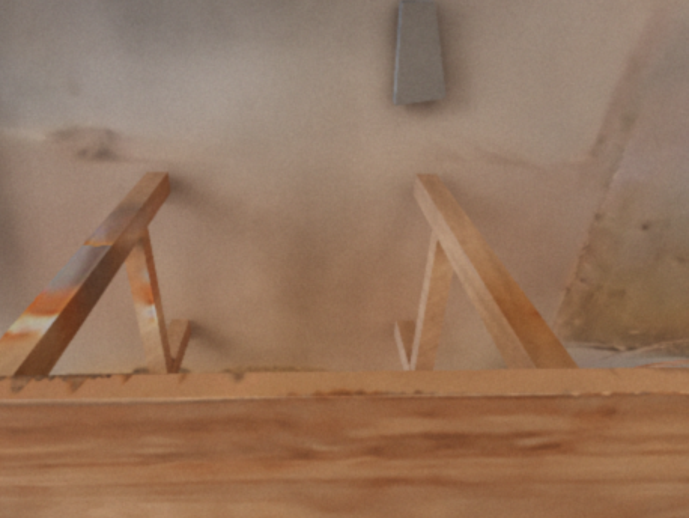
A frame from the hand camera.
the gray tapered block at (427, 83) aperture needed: 7.3 centimetres.
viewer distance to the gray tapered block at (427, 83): 82.6 centimetres.
